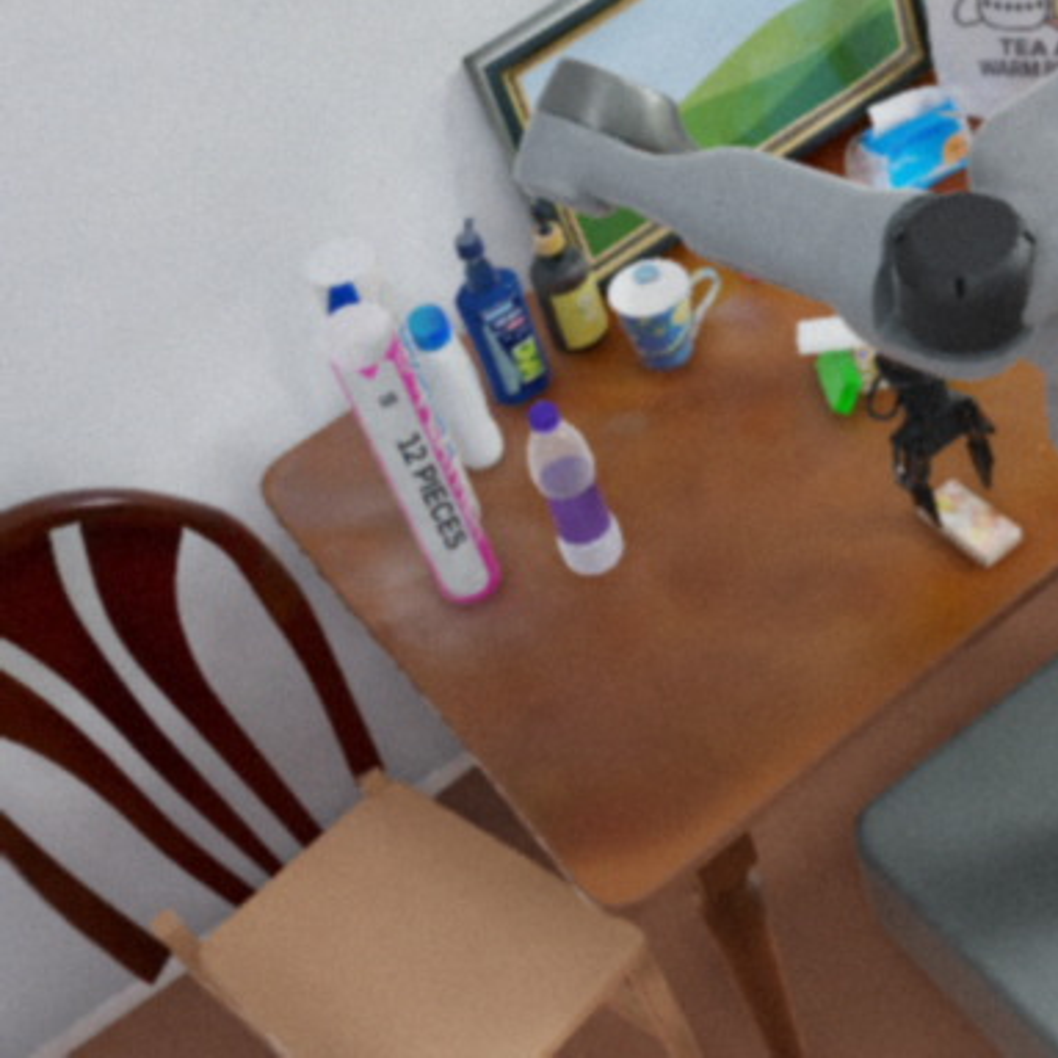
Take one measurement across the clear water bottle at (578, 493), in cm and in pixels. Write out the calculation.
Physical size: about 5.7 cm
Opposite edges: (547, 506), (598, 486)
Size in pixels = sqrt((598 - 547)^2 + (506 - 486)^2) = 55 px
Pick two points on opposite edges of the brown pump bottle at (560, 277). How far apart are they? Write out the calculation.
Physical size: about 7.3 cm
Opposite edges: (530, 288), (590, 268)
Size in pixels = sqrt((590 - 530)^2 + (288 - 268)^2) = 63 px
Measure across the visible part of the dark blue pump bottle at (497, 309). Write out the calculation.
Physical size: about 7.6 cm
Opposite edges: (461, 322), (524, 300)
Size in pixels = sqrt((524 - 461)^2 + (322 - 300)^2) = 67 px
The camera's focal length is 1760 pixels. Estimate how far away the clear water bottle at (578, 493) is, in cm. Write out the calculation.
Distance = focal length * physical size / size in pixels = 1760 * 5.7 / 55 = 182.4 cm
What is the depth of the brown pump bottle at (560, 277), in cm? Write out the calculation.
Distance = focal length * physical size / size in pixels = 1760 * 7.3 / 63 = 203.9 cm
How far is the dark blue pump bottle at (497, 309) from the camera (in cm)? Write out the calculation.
Distance = focal length * physical size / size in pixels = 1760 * 7.6 / 67 = 199.6 cm
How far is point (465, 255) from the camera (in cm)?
191.7
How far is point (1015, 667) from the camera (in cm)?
260.8
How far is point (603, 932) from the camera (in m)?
2.000
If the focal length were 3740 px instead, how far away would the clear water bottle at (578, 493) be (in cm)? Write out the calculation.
Distance = focal length * physical size / size in pixels = 3740 * 5.7 / 55 = 387.6 cm
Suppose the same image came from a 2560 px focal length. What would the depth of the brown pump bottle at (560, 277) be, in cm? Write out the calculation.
Distance = focal length * physical size / size in pixels = 2560 * 7.3 / 63 = 296.6 cm
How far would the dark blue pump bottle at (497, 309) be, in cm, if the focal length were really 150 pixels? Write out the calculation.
Distance = focal length * physical size / size in pixels = 150 * 7.6 / 67 = 17.0 cm
